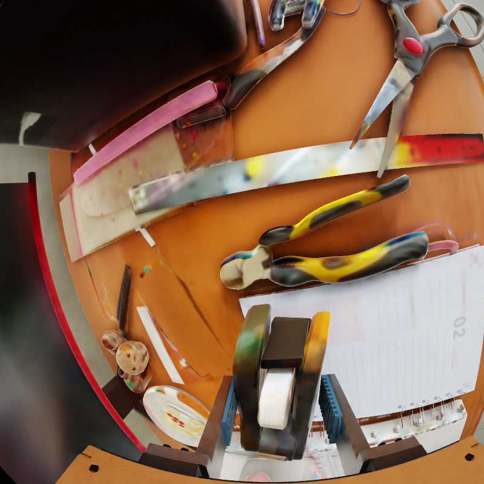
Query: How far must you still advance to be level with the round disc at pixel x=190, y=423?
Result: Close to 8.8 cm.
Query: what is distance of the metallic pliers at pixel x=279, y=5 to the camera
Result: 14.3 cm or so.
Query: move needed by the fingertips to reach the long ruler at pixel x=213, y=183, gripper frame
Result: It's 5.2 cm to the left, 14.0 cm up and 6.0 cm forward.
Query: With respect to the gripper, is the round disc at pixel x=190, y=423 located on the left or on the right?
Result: I'm going with left.
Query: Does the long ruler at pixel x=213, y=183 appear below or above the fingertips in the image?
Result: The long ruler at pixel x=213, y=183 appears above the fingertips in the image.
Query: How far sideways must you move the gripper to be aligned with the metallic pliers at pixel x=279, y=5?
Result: 0.2 cm to the right, roughly.
